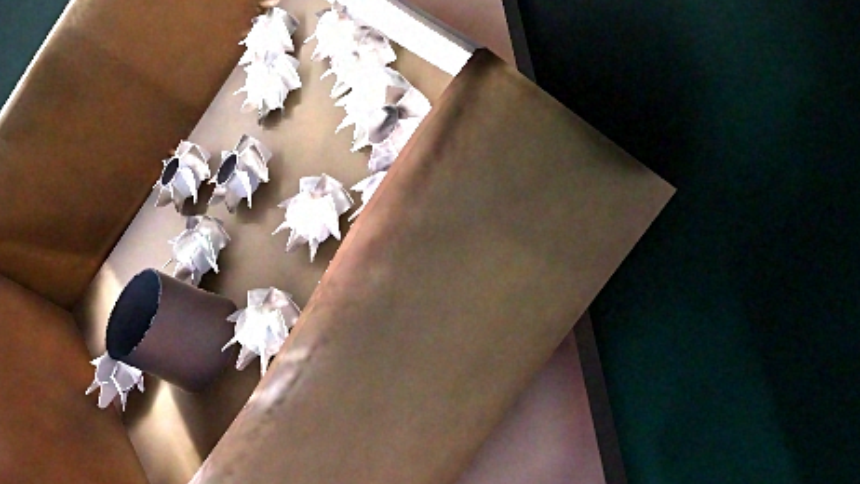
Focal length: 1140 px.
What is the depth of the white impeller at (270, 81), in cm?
73.0
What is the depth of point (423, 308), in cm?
40.9
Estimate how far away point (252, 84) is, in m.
0.688
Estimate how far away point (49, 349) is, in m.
0.704
